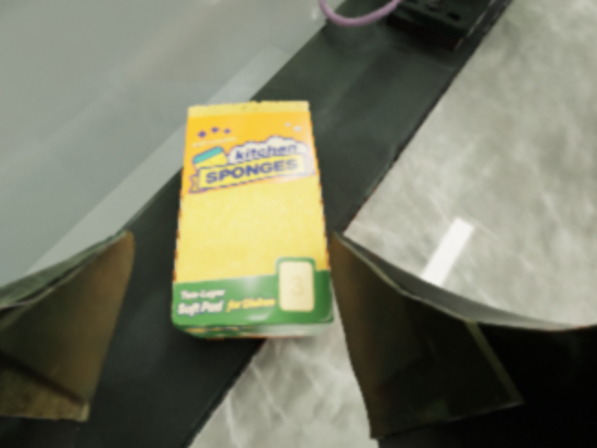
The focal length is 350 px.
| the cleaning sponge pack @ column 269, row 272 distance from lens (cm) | 16 |
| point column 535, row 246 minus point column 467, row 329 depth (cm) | 18 |
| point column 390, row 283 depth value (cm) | 10 |
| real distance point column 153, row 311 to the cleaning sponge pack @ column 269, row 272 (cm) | 10 |
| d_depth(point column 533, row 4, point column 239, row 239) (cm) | 17 |
